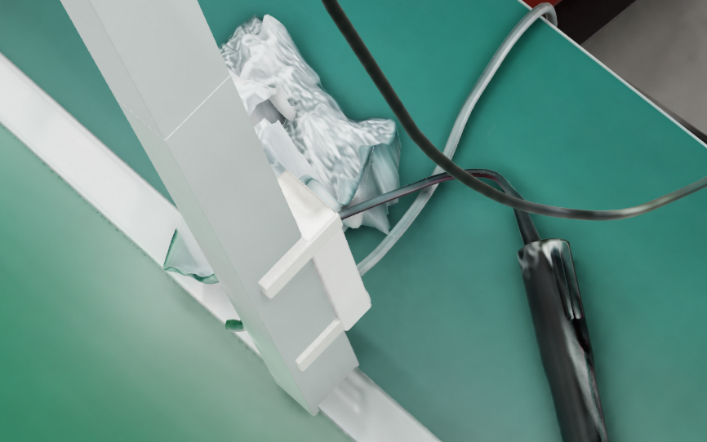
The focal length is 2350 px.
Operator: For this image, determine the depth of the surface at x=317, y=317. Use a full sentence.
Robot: The surface at x=317, y=317 appears at a camera distance of 5.2 ft.
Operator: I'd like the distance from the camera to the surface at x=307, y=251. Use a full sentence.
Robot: The z-distance from the camera to the surface at x=307, y=251 is 4.9 ft.
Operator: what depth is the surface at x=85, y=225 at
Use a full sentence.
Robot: The surface at x=85, y=225 lies at roughly 5.9 ft from the camera.
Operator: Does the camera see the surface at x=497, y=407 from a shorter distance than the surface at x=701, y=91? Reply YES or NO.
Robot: YES
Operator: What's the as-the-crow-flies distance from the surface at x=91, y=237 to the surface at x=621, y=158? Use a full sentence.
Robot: From the surface at x=91, y=237 to the surface at x=621, y=158 it is 1.3 ft.
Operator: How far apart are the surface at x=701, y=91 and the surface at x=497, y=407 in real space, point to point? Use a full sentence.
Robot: The Euclidean distance from the surface at x=701, y=91 to the surface at x=497, y=407 measures 3.3 ft.
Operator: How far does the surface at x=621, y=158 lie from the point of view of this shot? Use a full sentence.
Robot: In this image, the depth of the surface at x=621, y=158 is roughly 5.7 ft.
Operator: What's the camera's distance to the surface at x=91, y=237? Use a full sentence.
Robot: The surface at x=91, y=237 appears at a camera distance of 5.9 ft.
